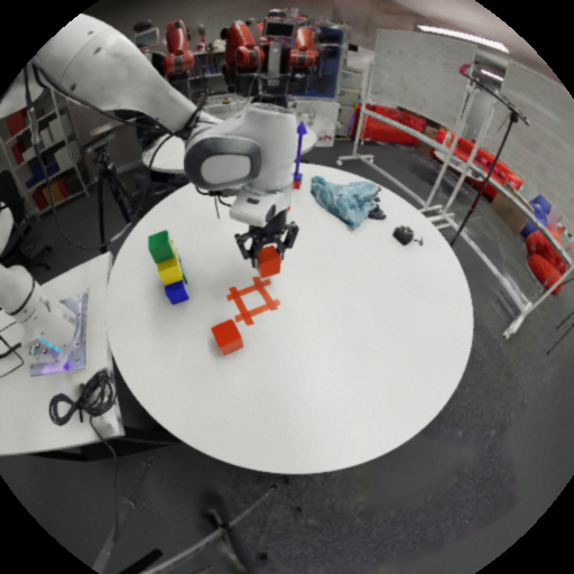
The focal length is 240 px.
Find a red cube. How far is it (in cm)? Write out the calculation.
Position in the image: (268, 268)
Edges: (268, 276), (270, 245)
Size in pixels = √((270 − 268)² + (276 − 245)²) = 31 px
Real size ≈ 7.2 cm
Distance = focal length × real size ÷ size in pixels = 240 × 7.2 ÷ 31 = 55.7 cm
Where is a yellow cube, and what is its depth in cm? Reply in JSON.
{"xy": [172, 269], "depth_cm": 48.7}
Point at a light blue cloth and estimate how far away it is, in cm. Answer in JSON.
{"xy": [351, 212], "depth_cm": 74.9}
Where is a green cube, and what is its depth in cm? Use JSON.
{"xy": [160, 240], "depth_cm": 46.3}
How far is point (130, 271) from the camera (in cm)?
59.8
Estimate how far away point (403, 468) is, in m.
0.85
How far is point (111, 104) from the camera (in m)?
0.18
